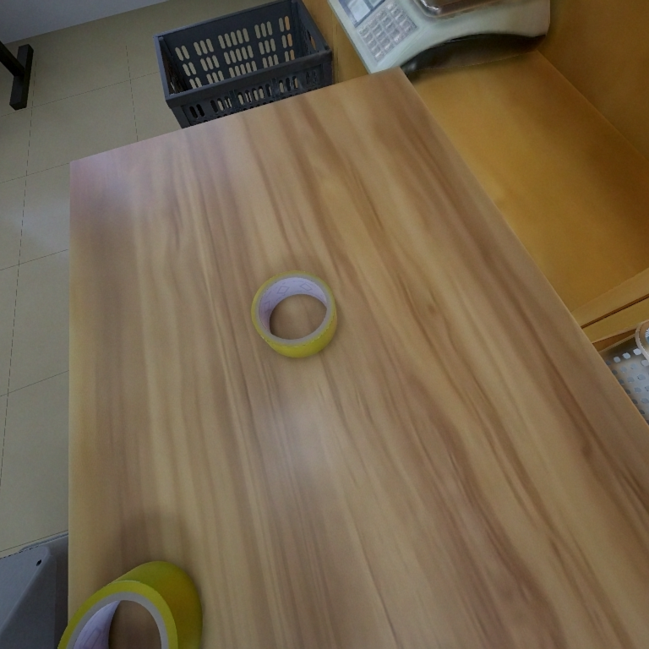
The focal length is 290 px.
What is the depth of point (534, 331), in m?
0.34
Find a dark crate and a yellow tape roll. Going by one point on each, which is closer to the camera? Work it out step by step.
Dark crate: pixel (193, 100), depth ≈ 84.3 cm
Yellow tape roll: pixel (297, 283), depth ≈ 35.6 cm
Compare the depths: 35.6 < 84.3
Closer: yellow tape roll
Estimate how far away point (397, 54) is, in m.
0.54
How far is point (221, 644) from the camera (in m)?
0.26
